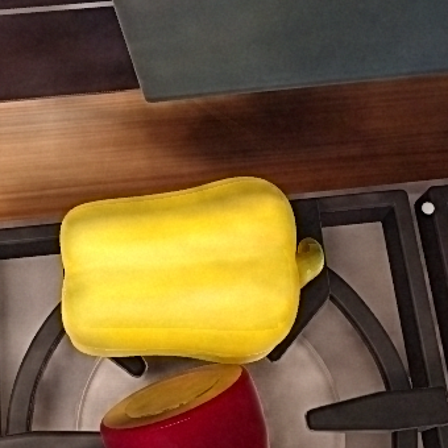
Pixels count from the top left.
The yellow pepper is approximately 4.2 cm in width.
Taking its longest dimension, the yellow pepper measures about 6.4 cm.
